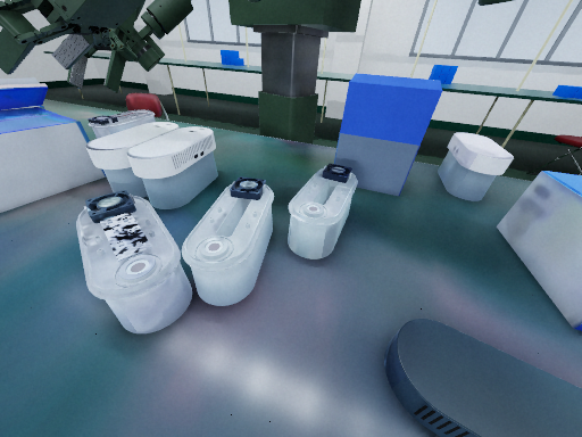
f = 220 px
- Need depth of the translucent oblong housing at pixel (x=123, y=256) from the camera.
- around 18.1 cm
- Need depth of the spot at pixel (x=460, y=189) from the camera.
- around 42.2 cm
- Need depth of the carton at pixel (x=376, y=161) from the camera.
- around 39.9 cm
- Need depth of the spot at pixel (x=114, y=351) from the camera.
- around 18.5 cm
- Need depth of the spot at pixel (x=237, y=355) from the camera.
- around 18.8 cm
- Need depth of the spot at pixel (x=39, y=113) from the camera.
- around 38.5 cm
